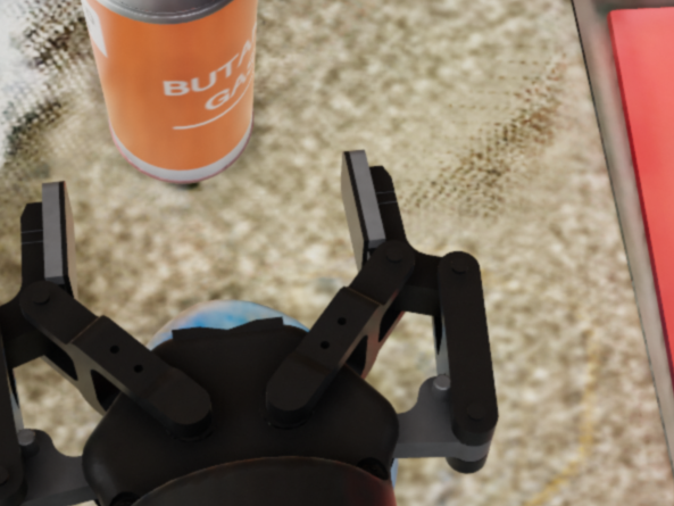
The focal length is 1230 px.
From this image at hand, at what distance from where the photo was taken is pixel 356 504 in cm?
29.4

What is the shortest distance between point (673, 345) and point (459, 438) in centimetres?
24.4

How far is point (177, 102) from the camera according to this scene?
469 mm

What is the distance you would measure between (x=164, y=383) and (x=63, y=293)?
46 millimetres

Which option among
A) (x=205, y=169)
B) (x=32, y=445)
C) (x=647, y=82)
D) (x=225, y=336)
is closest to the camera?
(x=32, y=445)

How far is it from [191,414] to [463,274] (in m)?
0.090

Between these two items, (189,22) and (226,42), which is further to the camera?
(226,42)

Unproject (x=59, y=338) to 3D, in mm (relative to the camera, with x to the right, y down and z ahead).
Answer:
(-76, 23, 338)

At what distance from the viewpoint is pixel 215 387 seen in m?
0.332

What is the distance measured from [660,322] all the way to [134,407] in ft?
0.984

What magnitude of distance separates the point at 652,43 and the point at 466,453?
317 mm

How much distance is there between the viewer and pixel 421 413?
0.337 metres

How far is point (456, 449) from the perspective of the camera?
1.101ft

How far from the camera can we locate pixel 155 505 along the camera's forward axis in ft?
0.958

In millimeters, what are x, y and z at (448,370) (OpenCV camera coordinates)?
(31, 32, 338)

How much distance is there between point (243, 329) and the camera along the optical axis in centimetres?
34.4

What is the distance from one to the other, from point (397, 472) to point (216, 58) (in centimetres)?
18.9

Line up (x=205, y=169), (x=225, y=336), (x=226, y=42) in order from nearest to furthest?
(x=225, y=336) → (x=226, y=42) → (x=205, y=169)

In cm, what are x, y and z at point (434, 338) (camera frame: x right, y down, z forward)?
(2.9, 2.5, 36.7)

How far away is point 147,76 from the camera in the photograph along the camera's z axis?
17.65 inches

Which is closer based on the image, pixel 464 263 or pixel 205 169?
pixel 464 263

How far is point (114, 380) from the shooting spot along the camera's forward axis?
0.328 m

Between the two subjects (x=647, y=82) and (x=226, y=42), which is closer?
(x=226, y=42)
